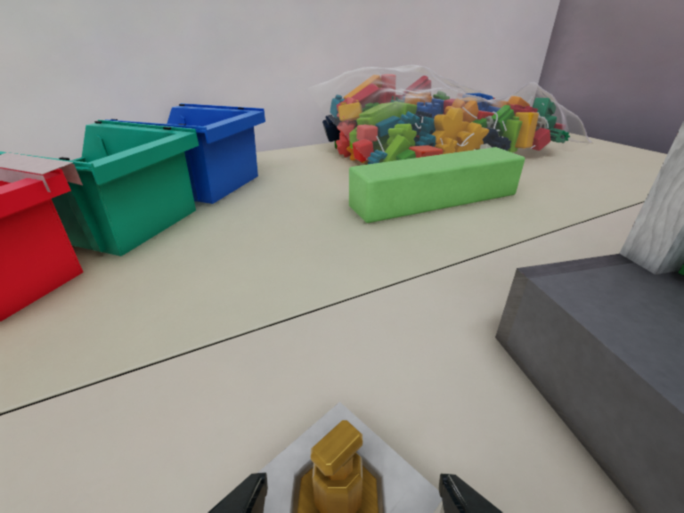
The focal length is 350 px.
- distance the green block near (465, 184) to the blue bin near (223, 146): 25.4 centimeters.
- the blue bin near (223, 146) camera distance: 37.1 centimeters.
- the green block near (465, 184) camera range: 35.8 centimeters.
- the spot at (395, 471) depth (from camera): 12.3 centimeters.
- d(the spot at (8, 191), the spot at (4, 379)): 10.5 centimeters.
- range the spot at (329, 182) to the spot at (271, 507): 36.3 centimeters.
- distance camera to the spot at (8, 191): 20.3 centimeters.
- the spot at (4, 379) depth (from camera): 18.7 centimeters.
